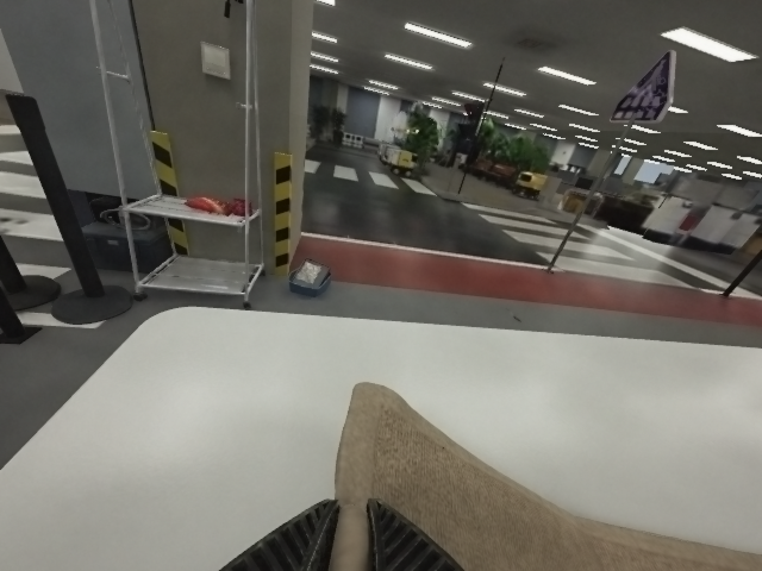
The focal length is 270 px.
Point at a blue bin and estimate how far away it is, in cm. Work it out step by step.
Pixel: (314, 284)
Endpoints: (291, 271), (328, 286)
Apparent span = sqrt((328 - 291)^2 + (286 - 271)^2) = 40 px
Real span ≈ 25.9 cm
Depth = focal length * real span / apparent span = 270 * 25.9 / 40 = 174.8 cm
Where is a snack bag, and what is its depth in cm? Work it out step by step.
Pixel: (207, 202)
Endpoints: (188, 200), (232, 209)
Apparent span = sqrt((232 - 188)^2 + (209 - 200)^2) = 45 px
Real span ≈ 24.4 cm
Depth = focal length * real span / apparent span = 270 * 24.4 / 45 = 146.4 cm
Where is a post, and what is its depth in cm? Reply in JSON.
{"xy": [95, 294], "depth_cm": 134.1}
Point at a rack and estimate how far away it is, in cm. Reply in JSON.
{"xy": [213, 269], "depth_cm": 170.0}
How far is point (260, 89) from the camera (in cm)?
141.7
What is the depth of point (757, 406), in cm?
36.8
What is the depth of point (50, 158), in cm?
108.5
